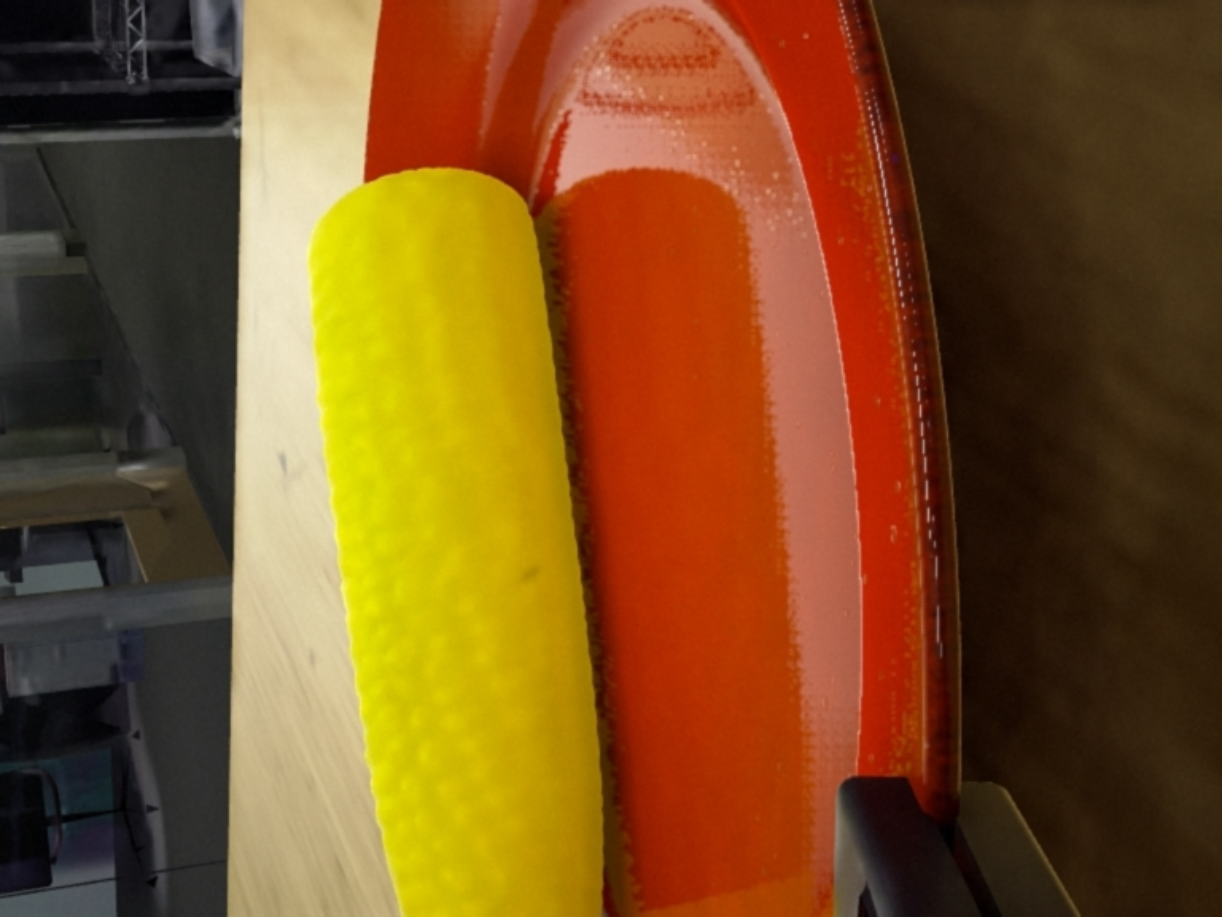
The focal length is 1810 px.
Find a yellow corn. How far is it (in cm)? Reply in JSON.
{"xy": [395, 421], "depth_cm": 30.4}
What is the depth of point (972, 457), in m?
0.23
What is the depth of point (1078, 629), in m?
0.21
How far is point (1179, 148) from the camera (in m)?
0.19
